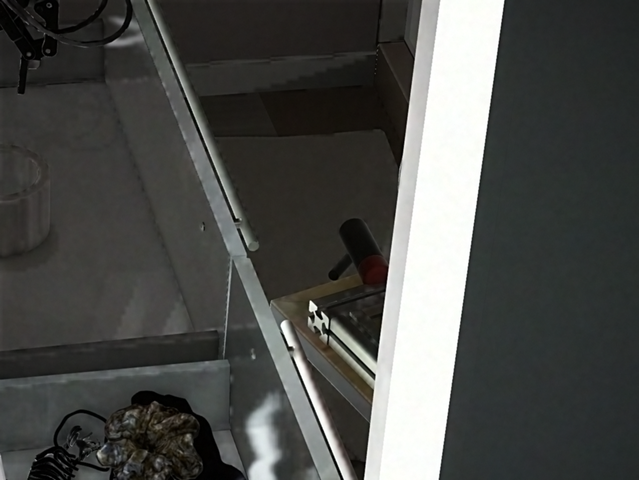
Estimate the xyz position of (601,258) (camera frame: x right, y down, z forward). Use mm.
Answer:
(155, 10, 1227)

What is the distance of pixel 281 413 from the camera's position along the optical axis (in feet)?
7.024

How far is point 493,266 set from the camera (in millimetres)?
1210

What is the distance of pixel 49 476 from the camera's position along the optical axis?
2.232 metres

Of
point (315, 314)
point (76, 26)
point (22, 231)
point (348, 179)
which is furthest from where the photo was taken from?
point (348, 179)

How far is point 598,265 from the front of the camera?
4.033 ft

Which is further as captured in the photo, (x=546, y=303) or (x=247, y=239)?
(x=247, y=239)

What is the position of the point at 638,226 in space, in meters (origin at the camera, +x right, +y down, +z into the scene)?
(0.175, -0.008, 1.220)

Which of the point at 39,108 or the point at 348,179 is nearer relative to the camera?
the point at 39,108

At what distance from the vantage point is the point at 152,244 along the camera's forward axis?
2.638 meters

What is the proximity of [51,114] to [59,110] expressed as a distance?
0.051ft

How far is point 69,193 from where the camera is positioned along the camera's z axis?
2714 mm

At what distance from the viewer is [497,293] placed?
1222mm

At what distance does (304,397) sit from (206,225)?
1.112 feet

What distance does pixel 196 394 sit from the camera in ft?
7.670

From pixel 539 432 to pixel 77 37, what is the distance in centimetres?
172.2

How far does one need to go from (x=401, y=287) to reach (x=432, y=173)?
0.077 metres

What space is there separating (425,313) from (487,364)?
4.6cm

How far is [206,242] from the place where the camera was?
2401 mm

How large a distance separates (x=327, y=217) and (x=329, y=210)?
0.024 meters

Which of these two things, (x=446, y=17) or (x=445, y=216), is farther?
(x=445, y=216)

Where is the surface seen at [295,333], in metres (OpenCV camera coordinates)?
(-0.025, 0.095, 2.255)

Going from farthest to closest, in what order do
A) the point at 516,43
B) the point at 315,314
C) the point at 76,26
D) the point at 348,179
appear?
the point at 348,179, the point at 315,314, the point at 76,26, the point at 516,43
